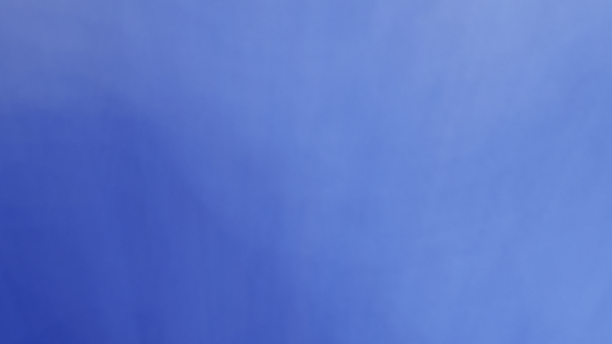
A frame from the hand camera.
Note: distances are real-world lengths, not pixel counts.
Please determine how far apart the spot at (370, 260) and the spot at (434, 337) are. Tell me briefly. ~1.2 centimeters
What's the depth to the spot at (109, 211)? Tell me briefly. Around 6.1 centimeters.
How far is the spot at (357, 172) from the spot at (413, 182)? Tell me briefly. Looks like 0.7 centimeters.
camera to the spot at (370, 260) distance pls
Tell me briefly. 6.8 centimeters from the camera.
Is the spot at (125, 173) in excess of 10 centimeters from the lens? No
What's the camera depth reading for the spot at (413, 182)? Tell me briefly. Maybe 6.3 centimeters.
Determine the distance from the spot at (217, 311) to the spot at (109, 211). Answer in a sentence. They're about 2.1 centimeters apart.
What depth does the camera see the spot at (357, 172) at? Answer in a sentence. That's 6.5 centimeters.
